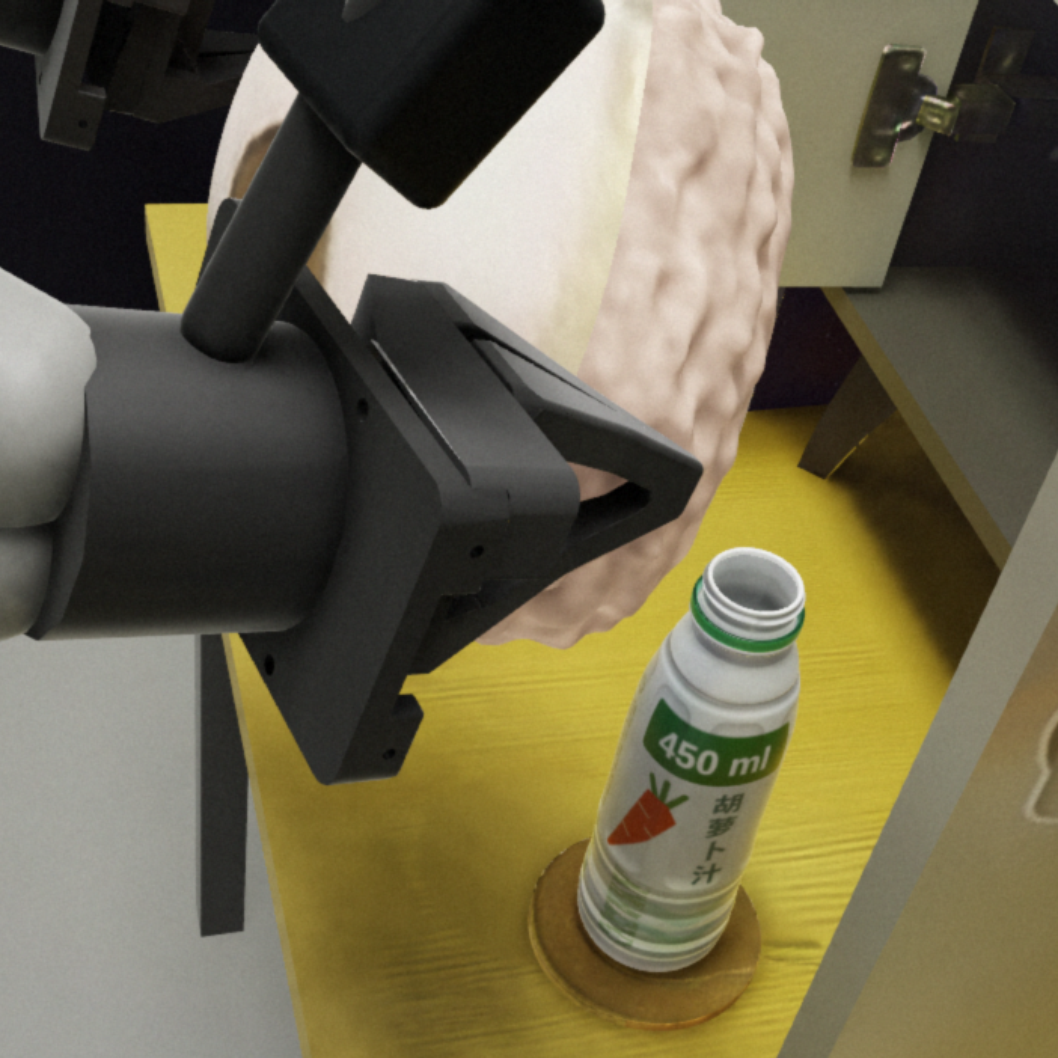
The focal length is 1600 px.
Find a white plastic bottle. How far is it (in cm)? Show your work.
Location: (704, 733)
Opposite edges: (621, 732), (774, 785)
Size in the image = sqrt((774 - 621)**2 + (785 - 732)**2) = 162 px
Real size ~ 6.0 cm
Distance = focal length * real size / size in the image = 1600 * 6.0 / 162 = 59.3 cm
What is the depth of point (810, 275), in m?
0.820
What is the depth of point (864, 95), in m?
0.753
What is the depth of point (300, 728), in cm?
28.7
